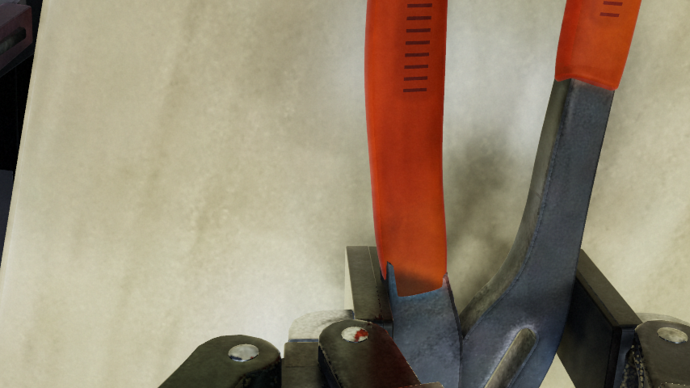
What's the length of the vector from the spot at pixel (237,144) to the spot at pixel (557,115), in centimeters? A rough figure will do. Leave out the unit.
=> 7
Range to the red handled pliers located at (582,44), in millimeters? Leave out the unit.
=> 129
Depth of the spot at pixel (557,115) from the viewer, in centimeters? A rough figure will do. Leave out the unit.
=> 14
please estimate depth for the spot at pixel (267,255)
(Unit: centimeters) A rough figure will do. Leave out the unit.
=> 18
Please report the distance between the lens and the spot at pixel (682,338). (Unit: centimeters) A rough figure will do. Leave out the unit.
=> 12
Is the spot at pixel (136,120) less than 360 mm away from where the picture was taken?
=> Yes
